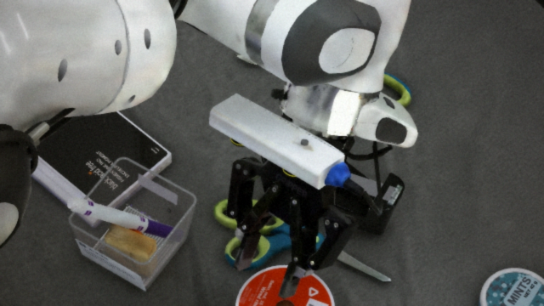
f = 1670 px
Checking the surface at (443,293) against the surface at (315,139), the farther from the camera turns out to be the surface at (443,293).
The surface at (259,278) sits 1.69 meters from the camera.
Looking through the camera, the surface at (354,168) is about 1.80 meters away.
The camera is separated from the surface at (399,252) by 1.79 meters.
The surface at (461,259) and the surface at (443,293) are 0.05 meters apart.
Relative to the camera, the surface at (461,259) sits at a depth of 1.79 meters.
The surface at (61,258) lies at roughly 1.77 meters from the camera.
